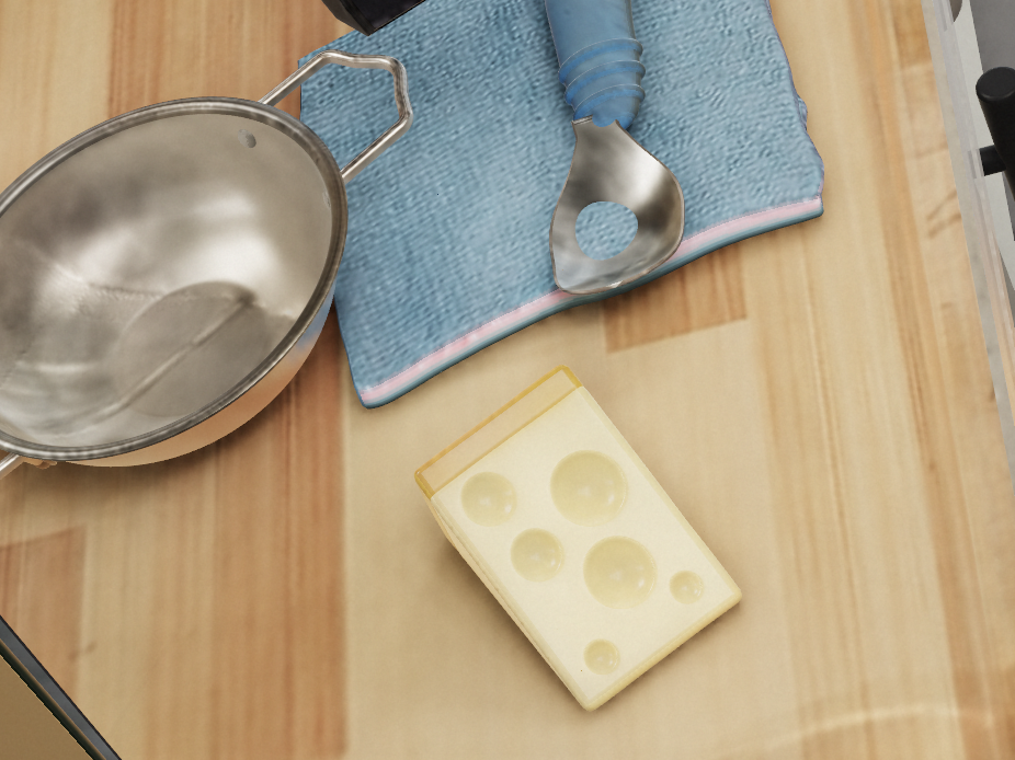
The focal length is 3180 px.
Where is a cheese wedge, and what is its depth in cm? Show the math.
Position in the image: (574, 497)
Opposite edges: (483, 419), (665, 656)
Size in pixels = sqrt((665 - 483)**2 + (656 - 419)**2) = 299 px
True size ~ 5.7 cm
Distance from the camera = focal length * true size / size in pixels = 3180 * 5.7 / 299 = 60.6 cm
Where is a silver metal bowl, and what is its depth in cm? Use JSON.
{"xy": [140, 332], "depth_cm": 70.5}
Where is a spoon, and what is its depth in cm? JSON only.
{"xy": [601, 68], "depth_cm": 67.8}
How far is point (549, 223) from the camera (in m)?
0.672
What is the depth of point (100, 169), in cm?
71.1
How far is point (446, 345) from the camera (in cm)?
66.3
